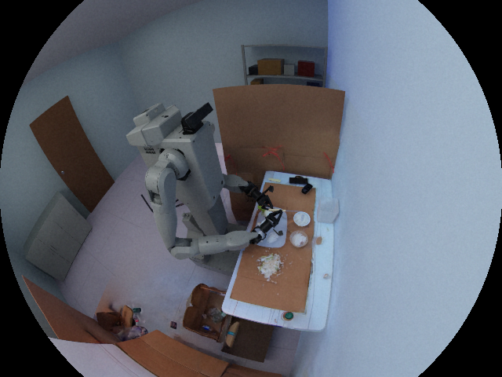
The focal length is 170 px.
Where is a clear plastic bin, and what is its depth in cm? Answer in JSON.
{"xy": [329, 215], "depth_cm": 106.8}
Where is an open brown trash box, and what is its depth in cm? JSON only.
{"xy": [201, 304], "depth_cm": 128.8}
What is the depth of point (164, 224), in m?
0.721
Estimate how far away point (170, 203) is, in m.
0.702
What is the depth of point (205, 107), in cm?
66.3
